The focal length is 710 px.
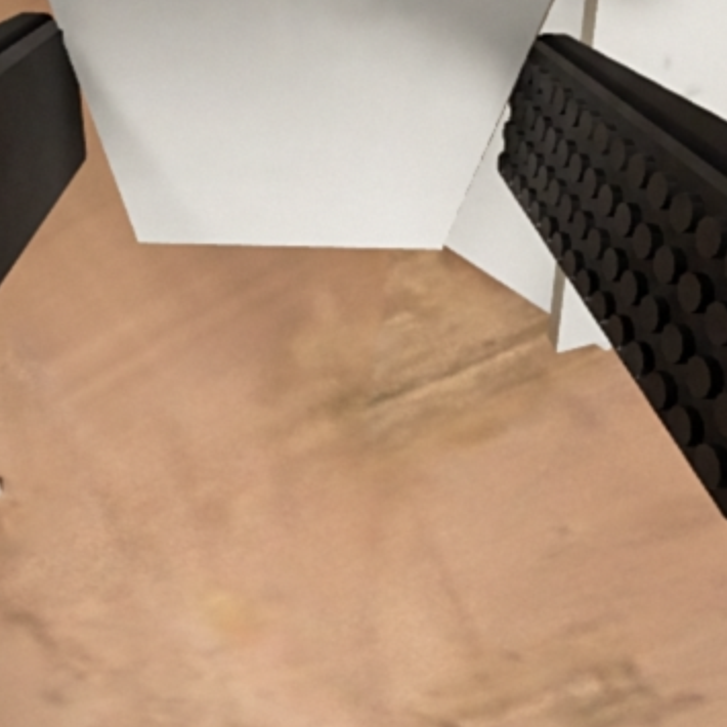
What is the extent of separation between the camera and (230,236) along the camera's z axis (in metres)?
0.10

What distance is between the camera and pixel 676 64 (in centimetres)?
12.0

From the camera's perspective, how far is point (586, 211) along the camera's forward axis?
0.07 m

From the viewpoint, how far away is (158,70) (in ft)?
0.28

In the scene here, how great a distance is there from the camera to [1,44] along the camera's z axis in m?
0.07

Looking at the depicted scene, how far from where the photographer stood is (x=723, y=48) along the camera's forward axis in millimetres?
119

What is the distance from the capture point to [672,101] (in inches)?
2.71

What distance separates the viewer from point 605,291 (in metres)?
0.07
